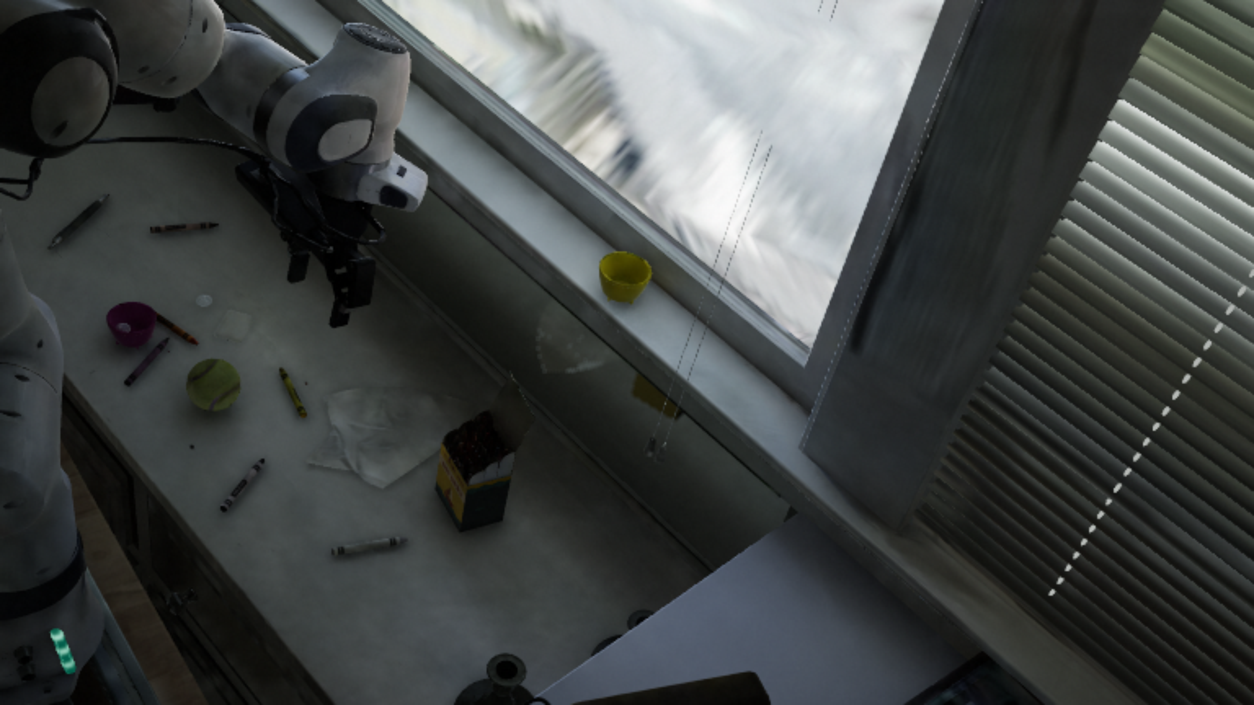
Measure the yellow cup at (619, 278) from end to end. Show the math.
Actual size ≈ 5.8 cm
Edge pixels: (599, 278), (651, 278)
Apparent size = 651 - 599 = 52 px
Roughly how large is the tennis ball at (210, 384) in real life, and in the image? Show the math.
Actual size ≈ 6.3 cm
Edge pixels: (186, 384), (240, 384)
Apparent size = 240 - 186 = 54 px
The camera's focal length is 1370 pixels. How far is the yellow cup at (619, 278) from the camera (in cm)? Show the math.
Depth = focal length * actual size / apparent size = 1370 * 5.8 / 52 = 152.8 cm
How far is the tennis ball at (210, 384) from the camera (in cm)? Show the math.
Depth = focal length * actual size / apparent size = 1370 * 6.3 / 54 = 159.8 cm
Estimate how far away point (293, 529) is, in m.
1.590
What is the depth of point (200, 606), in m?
1.706
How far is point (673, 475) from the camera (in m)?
1.629
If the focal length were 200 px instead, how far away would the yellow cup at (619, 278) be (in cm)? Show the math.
Depth = focal length * actual size / apparent size = 200 * 5.8 / 52 = 22.3 cm
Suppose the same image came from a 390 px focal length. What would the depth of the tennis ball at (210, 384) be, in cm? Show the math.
Depth = focal length * actual size / apparent size = 390 * 6.3 / 54 = 45.5 cm
